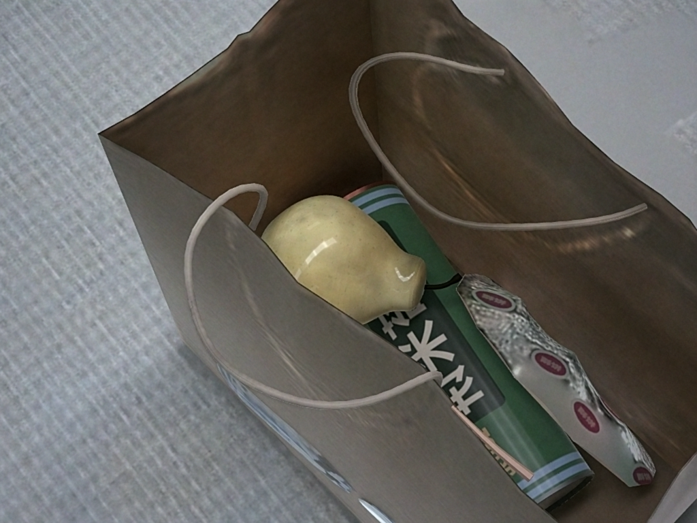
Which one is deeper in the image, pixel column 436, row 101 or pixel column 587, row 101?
Pixel column 587, row 101
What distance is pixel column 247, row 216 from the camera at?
About 30.4 inches
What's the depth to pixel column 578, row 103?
About 36.0 inches
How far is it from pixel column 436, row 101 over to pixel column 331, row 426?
About 6.7 inches
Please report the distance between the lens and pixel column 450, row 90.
About 27.0 inches
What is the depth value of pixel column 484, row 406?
About 30.3 inches
